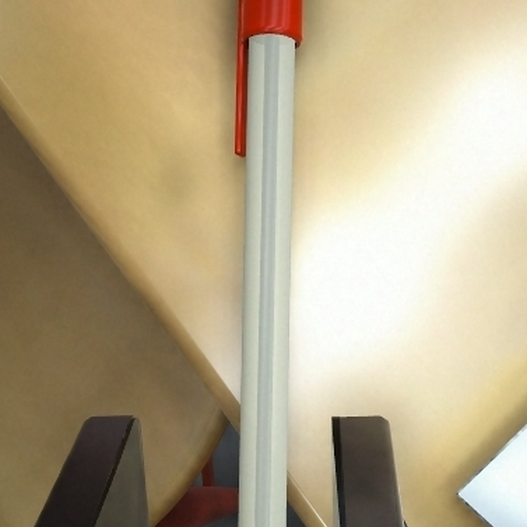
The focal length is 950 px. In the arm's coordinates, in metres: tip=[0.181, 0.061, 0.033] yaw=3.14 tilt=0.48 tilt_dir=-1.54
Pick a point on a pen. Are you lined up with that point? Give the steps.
Pen: pixel (264, 473)
Where the gripper would land: (266, 464)
Offset right in the image ≈ 0.000 m
Offset up in the image ≈ -0.002 m
Image right, in the arm's axes = (cos(yaw), sin(yaw)) = (cos(3.14), sin(3.14)) = (-1.000, 0.002)
Image up, in the arm's axes = (-sin(yaw), cos(yaw)) = (-0.002, -1.000)
Move = offset right * image right + offset up * image up = 0.000 * (-1.000, 0.002) + (-0.002) * (-0.002, -1.000) = (0.000, 0.002) m
Target = tip + move = (0.181, 0.061) + (0.000, 0.002) = (0.181, 0.063) m
Distance to move = sqrt(0.000^2 + 0.002^2) = 0.002 m
Lined up (within 0.02 m)? 0.002 < 0.02, so yes
